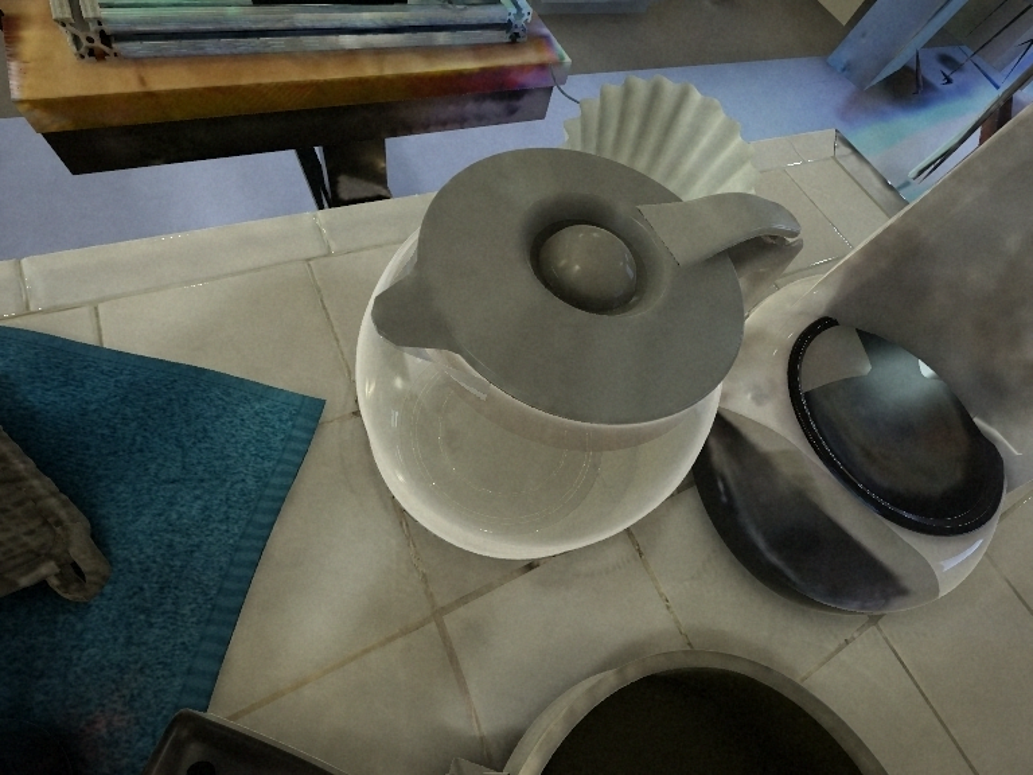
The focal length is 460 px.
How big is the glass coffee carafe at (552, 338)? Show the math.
Actual span ≈ 15.5 cm
Edge pixels: (449, 544), (637, 171)
Span in the image = sqrt((637 - 449)^2 + (544 - 171)^2) = 418 px
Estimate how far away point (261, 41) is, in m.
0.50
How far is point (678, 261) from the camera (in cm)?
14.3
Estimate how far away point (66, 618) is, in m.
0.19
